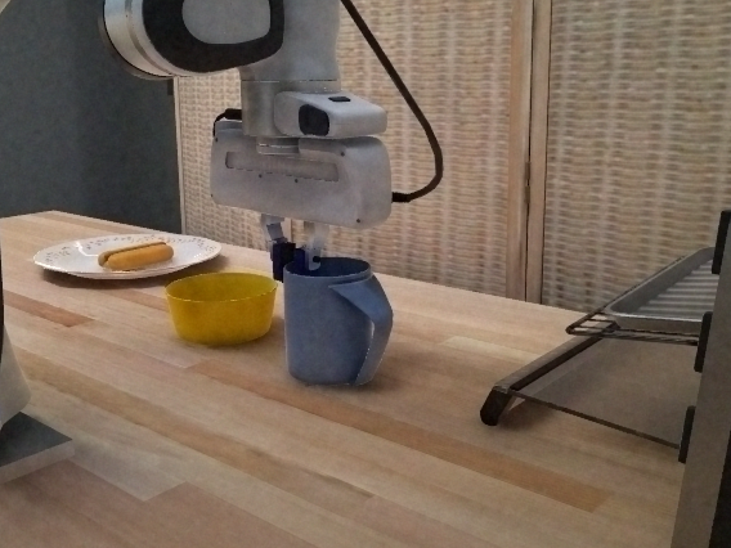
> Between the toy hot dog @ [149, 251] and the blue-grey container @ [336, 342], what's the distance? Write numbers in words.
Five hundred twenty-eight millimetres
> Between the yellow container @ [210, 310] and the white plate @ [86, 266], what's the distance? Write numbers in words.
Four hundred twenty millimetres
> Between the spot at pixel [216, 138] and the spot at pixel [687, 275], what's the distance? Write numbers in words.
Four hundred thirty-nine millimetres
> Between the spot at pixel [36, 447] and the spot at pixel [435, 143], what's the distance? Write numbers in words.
Three hundred fifty-nine millimetres
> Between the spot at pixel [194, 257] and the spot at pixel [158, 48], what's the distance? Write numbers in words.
Five hundred eighty-eight millimetres
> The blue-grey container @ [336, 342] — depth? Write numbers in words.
Seven hundred one millimetres
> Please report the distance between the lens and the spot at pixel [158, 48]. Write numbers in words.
Six hundred nine millimetres
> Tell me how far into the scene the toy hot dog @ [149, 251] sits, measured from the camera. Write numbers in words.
One thousand one hundred thirty-nine millimetres
